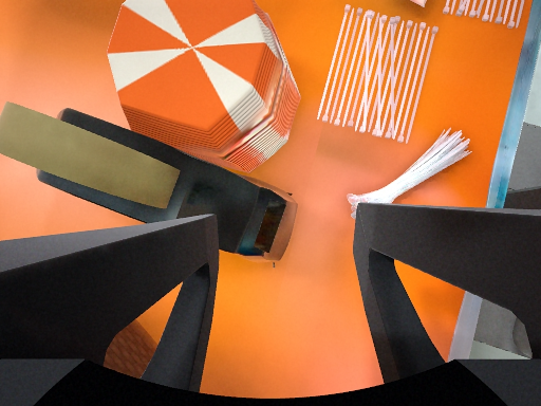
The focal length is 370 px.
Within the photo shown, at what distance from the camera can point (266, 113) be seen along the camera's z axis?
0.789 ft

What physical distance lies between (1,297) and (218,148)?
8.51 inches

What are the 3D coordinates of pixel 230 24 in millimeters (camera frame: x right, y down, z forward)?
(-23, -104, 216)

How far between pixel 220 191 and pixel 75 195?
3.45 inches

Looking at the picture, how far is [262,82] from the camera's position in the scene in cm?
22.4

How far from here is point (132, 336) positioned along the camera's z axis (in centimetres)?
26.7

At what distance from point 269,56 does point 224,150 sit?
2.53 inches

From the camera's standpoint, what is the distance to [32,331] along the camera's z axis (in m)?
0.026

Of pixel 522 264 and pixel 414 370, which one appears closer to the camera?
pixel 522 264

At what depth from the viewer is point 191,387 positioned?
69 millimetres

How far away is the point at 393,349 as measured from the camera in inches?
2.72

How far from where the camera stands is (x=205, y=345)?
3.14 inches

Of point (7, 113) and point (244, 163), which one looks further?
point (244, 163)

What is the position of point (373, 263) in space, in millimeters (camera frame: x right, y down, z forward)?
(23, 13, 82)

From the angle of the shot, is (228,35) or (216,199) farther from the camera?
(216,199)

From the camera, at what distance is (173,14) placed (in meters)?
0.218

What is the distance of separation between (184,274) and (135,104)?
7.08 inches

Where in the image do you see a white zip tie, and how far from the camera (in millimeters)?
[365, 117], 294 millimeters
